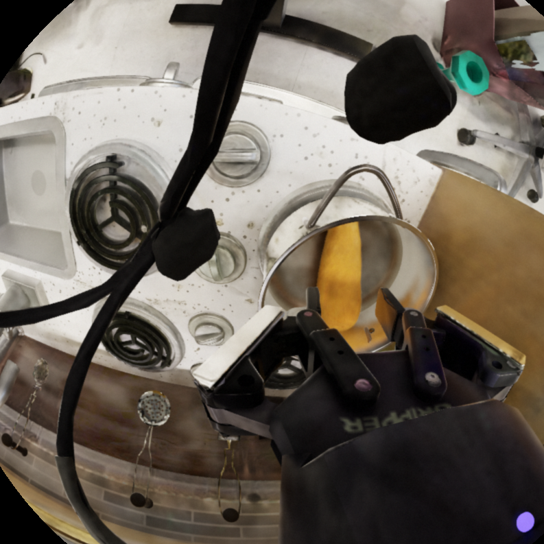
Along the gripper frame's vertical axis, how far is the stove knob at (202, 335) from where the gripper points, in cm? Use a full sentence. For the arm to point straight at the stove knob at (202, 335), its up/down shift in the gripper's frame is 7.6cm down.
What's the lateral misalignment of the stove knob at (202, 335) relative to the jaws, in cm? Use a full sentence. Compared with the fingertips, the stove knob at (202, 335) sits off to the side by 14.3cm to the left.
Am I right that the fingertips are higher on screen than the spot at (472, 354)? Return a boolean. True.
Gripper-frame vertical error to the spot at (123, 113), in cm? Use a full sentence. For the arm to point straight at the spot at (123, 113), its up/down shift in the tool frame is 15.1cm up.
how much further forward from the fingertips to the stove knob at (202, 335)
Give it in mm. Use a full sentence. Only counting the approach direction, the stove knob at (202, 335) is forward of the fingertip plane by 58mm.
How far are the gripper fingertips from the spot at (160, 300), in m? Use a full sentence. From the fingertips, the distance to the spot at (160, 300) comes to 0.195m.
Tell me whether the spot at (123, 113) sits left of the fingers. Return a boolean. True
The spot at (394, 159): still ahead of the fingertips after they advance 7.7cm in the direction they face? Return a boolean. False
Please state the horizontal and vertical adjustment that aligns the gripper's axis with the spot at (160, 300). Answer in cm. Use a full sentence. The in-plane displacement from the gripper axis to the spot at (160, 300) amounts to 18.4cm to the left and 3.2cm down.
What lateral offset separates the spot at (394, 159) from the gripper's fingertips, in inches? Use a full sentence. Relative to the jaws, the side-to-side position of the spot at (394, 159) is 1.9in to the right.
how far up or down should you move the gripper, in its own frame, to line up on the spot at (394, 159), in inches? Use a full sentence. The up/down move of the end effector in its own frame that lines it up with the spot at (394, 159) is 4.1in up.
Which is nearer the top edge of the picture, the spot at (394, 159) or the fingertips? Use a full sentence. The spot at (394, 159) is closer to the top edge than the fingertips.
